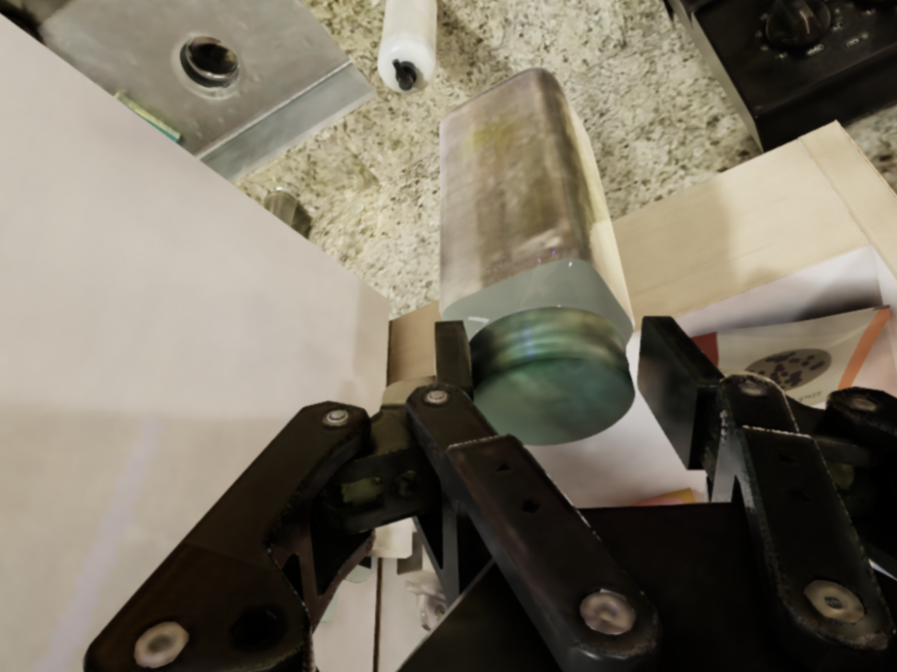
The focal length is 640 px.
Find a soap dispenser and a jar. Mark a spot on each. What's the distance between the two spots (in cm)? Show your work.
Soap dispenser: pixel (406, 29), depth: about 69.0 cm
Jar: pixel (538, 249), depth: about 16.4 cm
Gap in the image plane: about 26.8 cm
Depth gap = 69.0 - 16.4 = 52.6 cm
Straight-line distance = sqrt(gap in the image plane^2 + depth gap^2) = sqrt(26.8^2 + 52.6^2) = 59.0 cm
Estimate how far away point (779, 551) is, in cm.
7.6
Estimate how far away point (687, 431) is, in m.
0.136
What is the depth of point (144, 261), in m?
0.228
